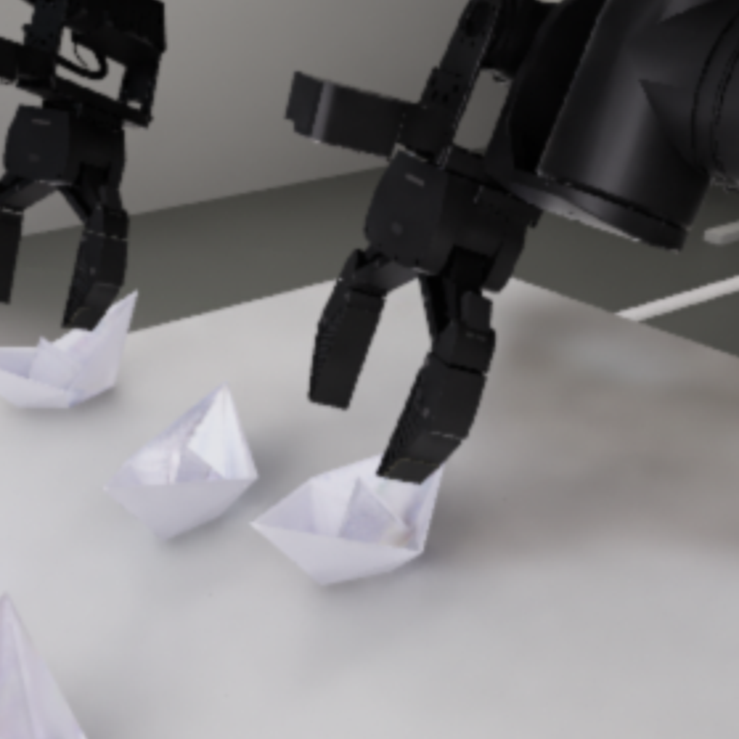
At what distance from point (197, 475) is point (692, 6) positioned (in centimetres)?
41.4

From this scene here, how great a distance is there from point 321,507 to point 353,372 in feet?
0.285

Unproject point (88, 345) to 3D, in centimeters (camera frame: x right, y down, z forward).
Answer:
(-23.9, -1.9, 93.1)

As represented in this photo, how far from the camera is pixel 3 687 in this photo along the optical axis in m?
0.522

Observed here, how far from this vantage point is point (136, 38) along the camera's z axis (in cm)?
85.4

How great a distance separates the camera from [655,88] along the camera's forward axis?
0.482 m

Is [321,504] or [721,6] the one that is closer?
[721,6]

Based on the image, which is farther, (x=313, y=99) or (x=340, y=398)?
(x=340, y=398)

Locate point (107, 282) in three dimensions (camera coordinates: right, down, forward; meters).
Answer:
(-0.196, -0.064, 0.822)

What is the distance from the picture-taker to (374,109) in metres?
0.539

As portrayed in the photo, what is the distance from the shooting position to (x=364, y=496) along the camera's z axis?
65.1cm

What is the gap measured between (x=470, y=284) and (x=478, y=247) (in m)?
0.020

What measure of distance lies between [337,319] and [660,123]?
25.4 centimetres

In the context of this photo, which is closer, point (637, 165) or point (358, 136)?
point (637, 165)

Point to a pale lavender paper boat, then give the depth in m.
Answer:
(364, 507), 0.653 m

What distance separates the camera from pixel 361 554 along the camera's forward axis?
63.0cm

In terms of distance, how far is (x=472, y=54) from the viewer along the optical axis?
564mm

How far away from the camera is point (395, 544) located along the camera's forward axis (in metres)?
0.678
